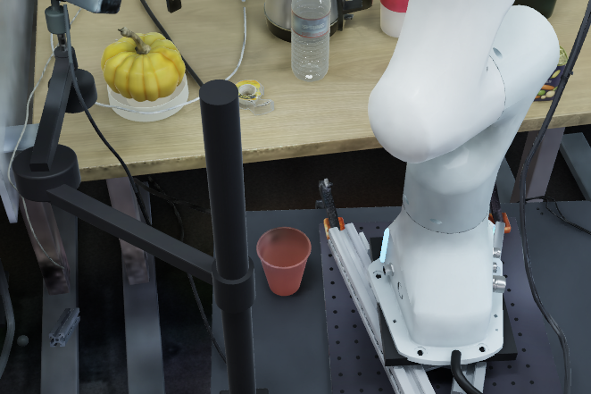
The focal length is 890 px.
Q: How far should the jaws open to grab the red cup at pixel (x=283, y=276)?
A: 0.07 m
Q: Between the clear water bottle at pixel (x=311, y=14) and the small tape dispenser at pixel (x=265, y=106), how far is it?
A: 0.17 m
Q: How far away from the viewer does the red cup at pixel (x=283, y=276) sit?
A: 1.23 m
